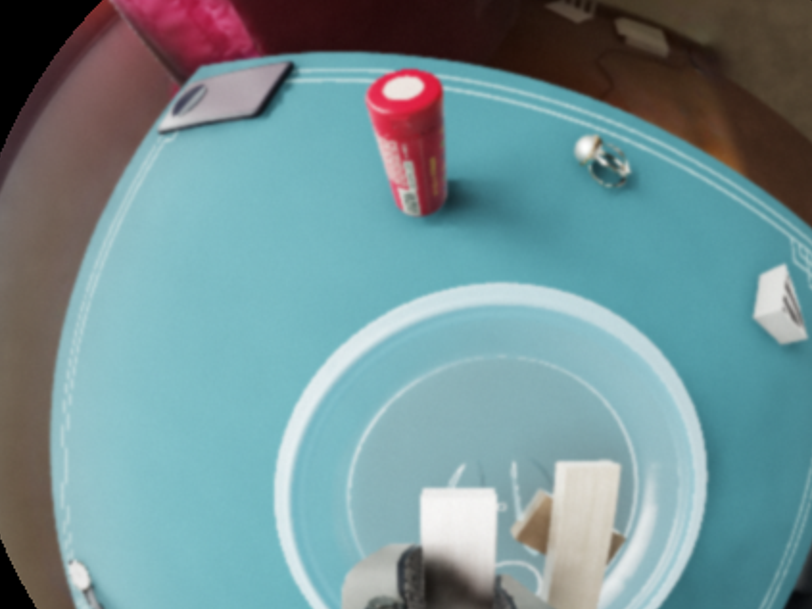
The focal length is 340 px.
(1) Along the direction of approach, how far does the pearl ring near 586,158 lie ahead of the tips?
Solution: 3.4 cm.
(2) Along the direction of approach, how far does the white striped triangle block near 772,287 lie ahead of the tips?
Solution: 3.1 cm.
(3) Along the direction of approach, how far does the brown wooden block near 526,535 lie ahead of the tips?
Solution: 3.0 cm.
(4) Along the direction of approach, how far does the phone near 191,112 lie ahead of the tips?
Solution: 3.9 cm.
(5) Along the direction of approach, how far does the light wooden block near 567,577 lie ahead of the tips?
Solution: 1.5 cm.
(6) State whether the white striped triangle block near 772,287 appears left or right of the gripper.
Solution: Right.
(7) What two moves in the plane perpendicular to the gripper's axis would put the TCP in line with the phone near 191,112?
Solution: 26.9 cm left; 34.9 cm up.
